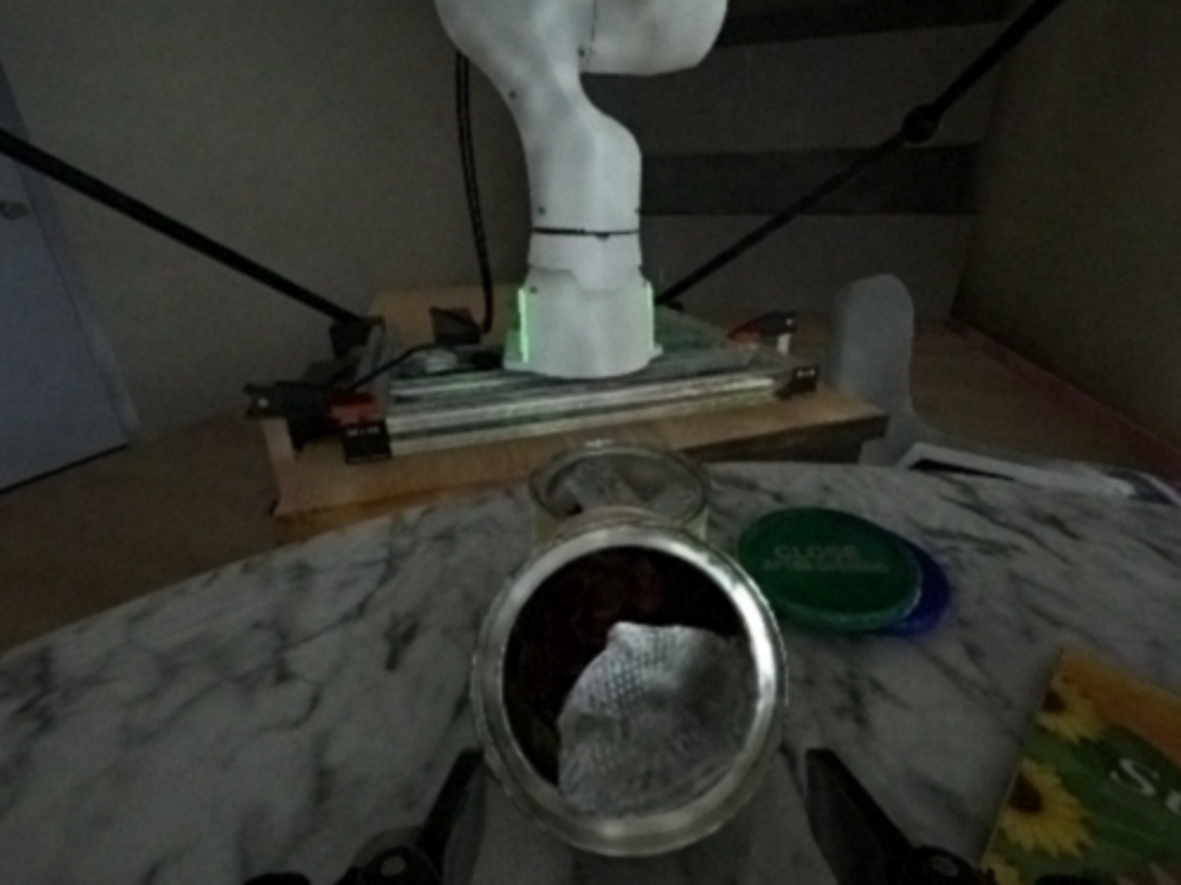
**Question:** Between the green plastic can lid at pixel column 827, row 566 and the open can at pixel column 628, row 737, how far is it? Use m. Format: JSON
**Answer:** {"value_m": 0.155}

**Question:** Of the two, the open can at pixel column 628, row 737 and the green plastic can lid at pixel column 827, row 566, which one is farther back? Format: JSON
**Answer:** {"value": "green plastic can lid"}

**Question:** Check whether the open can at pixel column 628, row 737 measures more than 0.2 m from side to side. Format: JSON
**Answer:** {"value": false}

